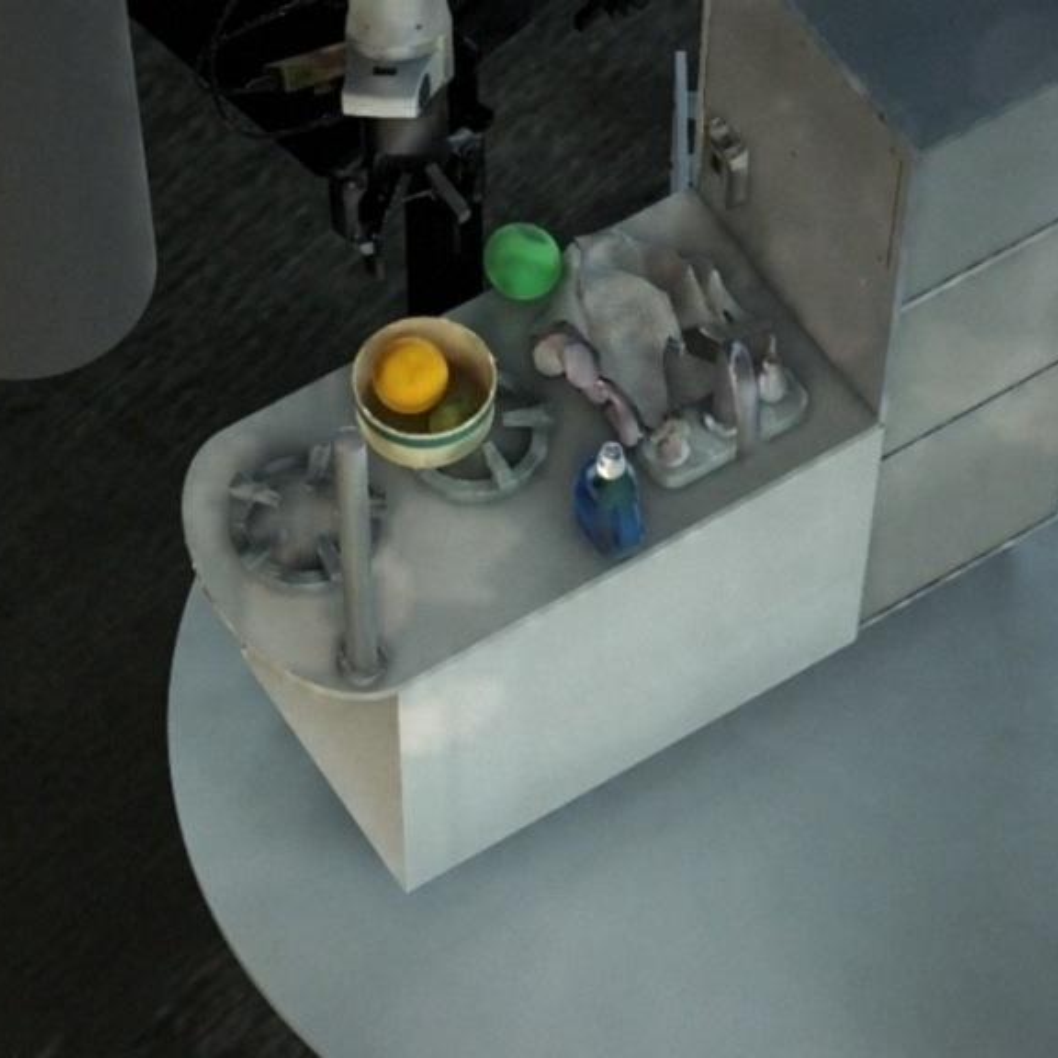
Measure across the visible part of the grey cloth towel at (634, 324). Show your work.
Real size ≈ 17.7 cm
Edges: (563, 259), (708, 392)
Apparent size = √((708 - 563)² + (392 - 259)²) = 197 px
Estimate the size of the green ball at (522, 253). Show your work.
Real size ≈ 6.6 cm
Edges: (522, 224), (522, 299)
Apparent size = 299 - 224 = 75 px
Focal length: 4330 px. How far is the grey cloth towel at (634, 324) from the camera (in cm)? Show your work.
Depth = focal length × real size / apparent size = 4330 × 17.7 / 197 = 389.0 cm
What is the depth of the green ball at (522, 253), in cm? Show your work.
Depth = focal length × real size / apparent size = 4330 × 6.6 / 75 = 381.0 cm
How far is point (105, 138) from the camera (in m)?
2.264
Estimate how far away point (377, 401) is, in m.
3.753
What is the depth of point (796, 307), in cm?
381.8
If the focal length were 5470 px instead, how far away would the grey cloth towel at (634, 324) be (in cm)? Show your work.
Depth = focal length × real size / apparent size = 5470 × 17.7 / 197 = 491.5 cm
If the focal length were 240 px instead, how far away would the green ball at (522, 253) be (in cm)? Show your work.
Depth = focal length × real size / apparent size = 240 × 6.6 / 75 = 21.1 cm
